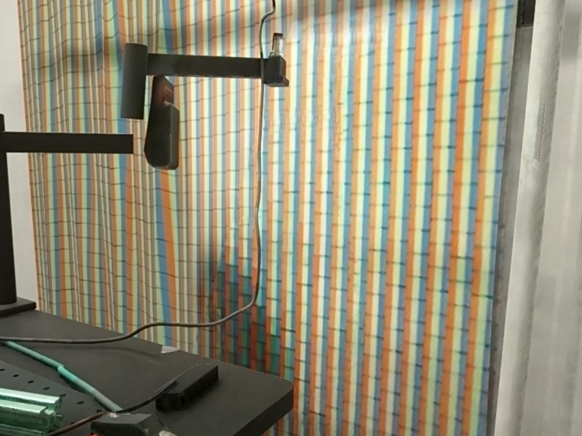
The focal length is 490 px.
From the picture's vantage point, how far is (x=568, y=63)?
2.874 ft

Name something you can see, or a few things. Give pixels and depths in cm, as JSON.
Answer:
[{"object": "black hub", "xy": [209, 375], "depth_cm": 47.4}]

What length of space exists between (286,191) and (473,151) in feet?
1.35

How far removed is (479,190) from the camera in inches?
36.28

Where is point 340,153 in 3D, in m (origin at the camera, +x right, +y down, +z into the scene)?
(0.105, -0.136, 1.059)

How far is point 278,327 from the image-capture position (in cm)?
118.1

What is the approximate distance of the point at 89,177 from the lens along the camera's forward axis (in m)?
1.52

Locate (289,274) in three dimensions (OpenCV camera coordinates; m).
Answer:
(-0.005, 0.136, 1.151)

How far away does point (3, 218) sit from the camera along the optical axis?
68.8cm

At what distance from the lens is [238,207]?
3.984ft

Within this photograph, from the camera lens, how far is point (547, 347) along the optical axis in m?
0.92

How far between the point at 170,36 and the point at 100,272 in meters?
0.76

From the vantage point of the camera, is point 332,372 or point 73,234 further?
point 73,234

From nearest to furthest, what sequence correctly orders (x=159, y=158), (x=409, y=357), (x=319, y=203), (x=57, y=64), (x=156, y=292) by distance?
(x=159, y=158) < (x=409, y=357) < (x=319, y=203) < (x=156, y=292) < (x=57, y=64)

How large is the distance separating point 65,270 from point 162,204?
1.806 ft

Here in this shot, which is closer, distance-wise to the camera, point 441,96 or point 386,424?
point 441,96

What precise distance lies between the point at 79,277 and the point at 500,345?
1.26 meters

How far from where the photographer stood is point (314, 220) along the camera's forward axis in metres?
1.10
